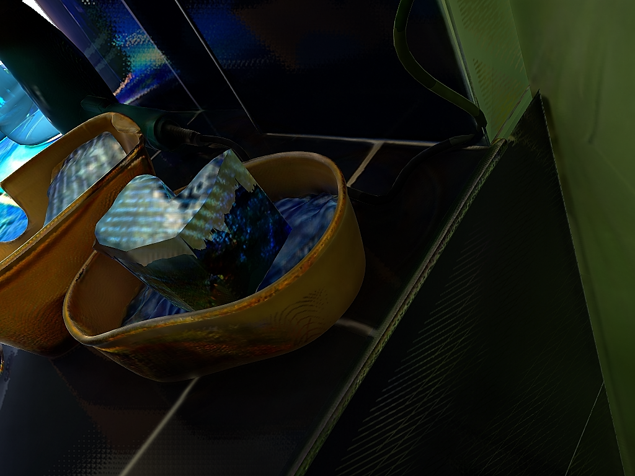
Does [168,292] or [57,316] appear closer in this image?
[168,292]

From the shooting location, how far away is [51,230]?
340mm

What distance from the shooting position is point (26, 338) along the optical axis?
37.1 centimetres

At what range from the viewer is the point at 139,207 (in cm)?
27.9

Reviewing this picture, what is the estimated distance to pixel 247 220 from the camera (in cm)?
27.4

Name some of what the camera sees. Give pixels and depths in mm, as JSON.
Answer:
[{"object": "basket", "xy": [312, 289], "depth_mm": 261}, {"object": "dark green cable", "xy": [399, 17], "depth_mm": 254}]

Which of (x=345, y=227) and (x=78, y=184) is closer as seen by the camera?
(x=345, y=227)

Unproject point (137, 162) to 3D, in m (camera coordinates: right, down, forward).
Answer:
(-0.126, -0.053, 0.364)

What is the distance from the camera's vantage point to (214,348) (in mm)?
285

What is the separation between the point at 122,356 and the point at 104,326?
61mm

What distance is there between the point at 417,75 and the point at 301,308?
139 millimetres

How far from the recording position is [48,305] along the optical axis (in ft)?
1.202

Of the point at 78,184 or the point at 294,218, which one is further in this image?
the point at 78,184

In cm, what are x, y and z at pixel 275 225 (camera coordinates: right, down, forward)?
(-2.3, -0.7, 29.1)

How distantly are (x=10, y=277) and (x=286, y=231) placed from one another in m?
0.190

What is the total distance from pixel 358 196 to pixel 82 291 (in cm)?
19.4

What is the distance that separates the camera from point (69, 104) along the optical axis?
0.578m

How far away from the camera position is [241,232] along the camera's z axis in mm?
271
